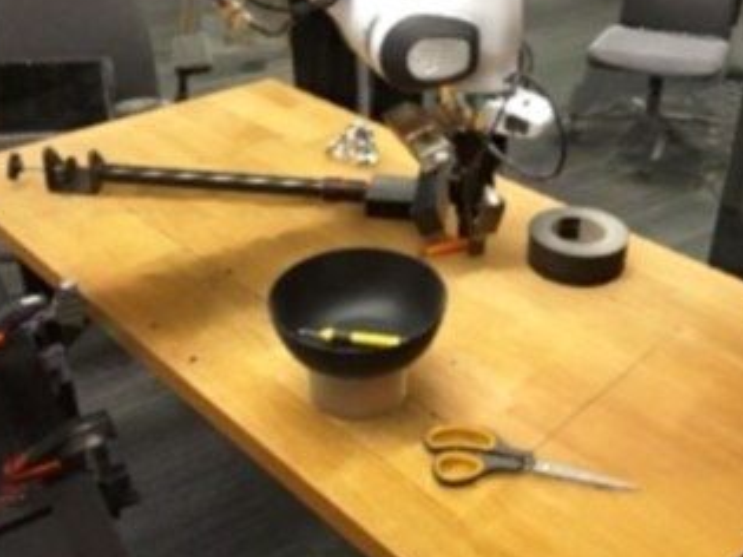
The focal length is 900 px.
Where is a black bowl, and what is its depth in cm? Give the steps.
Pixel: (319, 286)
Edge pixels: (268, 315), (442, 315)
Size in the image = 442 - 268 = 174 px
Real size ≈ 16.6 cm
Distance = focal length · real size / size in the image = 900 · 16.6 / 174 = 85.9 cm
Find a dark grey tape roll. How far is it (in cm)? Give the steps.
Pixel: (555, 251)
Edge pixels: (526, 247), (626, 247)
Size in the image = 626 - 526 = 100 px
Real size ≈ 12.2 cm
Distance = focal length · real size / size in the image = 900 · 12.2 / 100 = 109.8 cm
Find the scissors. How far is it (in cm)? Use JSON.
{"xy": [501, 456], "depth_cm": 82.5}
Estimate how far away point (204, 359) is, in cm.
93.9
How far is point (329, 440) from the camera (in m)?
0.841
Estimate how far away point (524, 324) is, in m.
1.018
